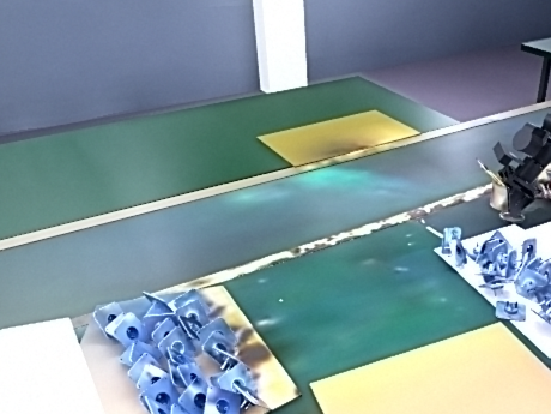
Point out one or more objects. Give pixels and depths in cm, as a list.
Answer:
- tan cardboard sheet [434,395]: 106.2 cm

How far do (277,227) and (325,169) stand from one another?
1.303 feet

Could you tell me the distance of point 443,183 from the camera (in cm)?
186.6

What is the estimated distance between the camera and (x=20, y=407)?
1134mm

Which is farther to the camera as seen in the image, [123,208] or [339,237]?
[123,208]

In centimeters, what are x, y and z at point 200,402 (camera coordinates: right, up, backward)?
(-13.1, -34.7, -107.6)

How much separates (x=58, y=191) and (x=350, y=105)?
1.185 metres

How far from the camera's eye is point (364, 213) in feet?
5.664

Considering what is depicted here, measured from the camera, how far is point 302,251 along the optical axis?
155.8 cm

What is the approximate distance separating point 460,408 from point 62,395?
0.727 m

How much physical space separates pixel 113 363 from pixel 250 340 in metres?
0.271

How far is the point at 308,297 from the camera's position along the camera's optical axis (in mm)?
1379

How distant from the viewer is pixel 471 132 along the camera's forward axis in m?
2.223

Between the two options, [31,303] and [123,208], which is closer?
[31,303]

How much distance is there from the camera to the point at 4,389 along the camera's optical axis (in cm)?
118.2

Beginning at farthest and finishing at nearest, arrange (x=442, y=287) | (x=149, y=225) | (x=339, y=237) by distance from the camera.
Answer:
1. (x=149, y=225)
2. (x=339, y=237)
3. (x=442, y=287)

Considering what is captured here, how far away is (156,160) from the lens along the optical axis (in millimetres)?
2153

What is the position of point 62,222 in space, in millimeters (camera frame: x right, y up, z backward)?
(-579, -51, -1789)
